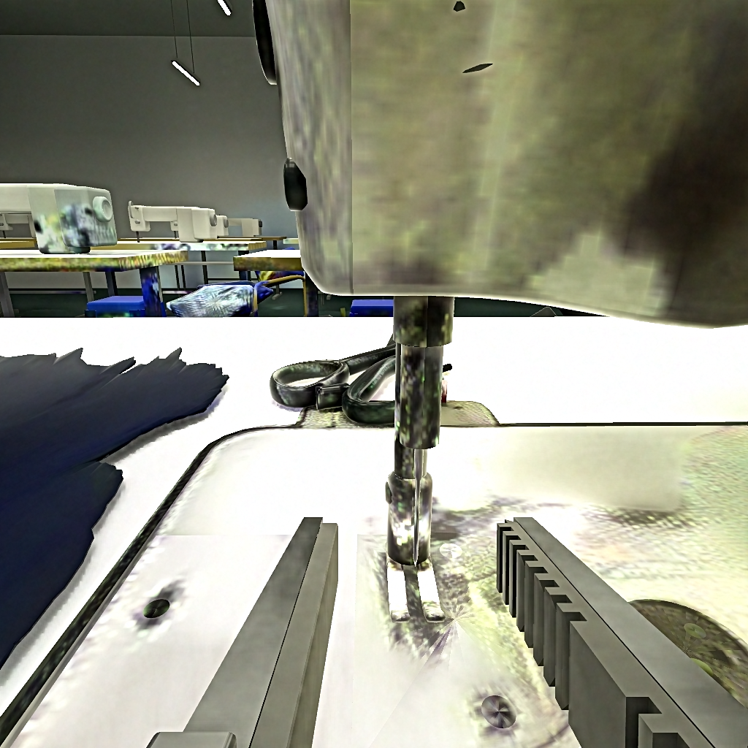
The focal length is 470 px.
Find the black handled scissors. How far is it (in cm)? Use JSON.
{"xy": [358, 409], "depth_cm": 18.7}
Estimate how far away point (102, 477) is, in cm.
14.3
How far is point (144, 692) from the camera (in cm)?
8.0
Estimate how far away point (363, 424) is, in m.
0.19
